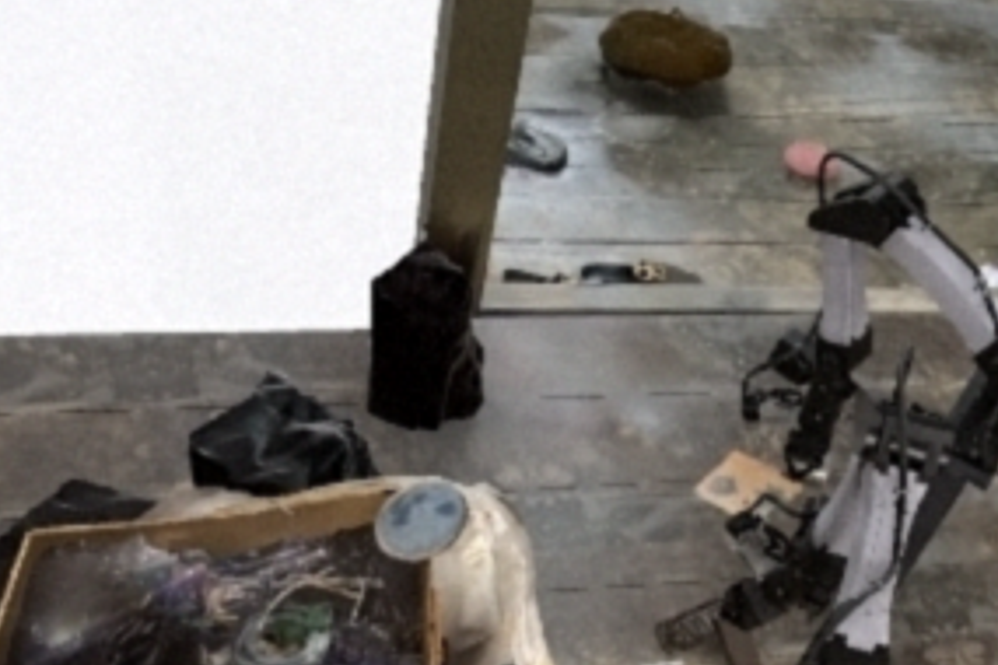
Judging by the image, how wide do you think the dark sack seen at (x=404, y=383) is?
0.5 ft
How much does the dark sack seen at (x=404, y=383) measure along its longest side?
1.1 ft
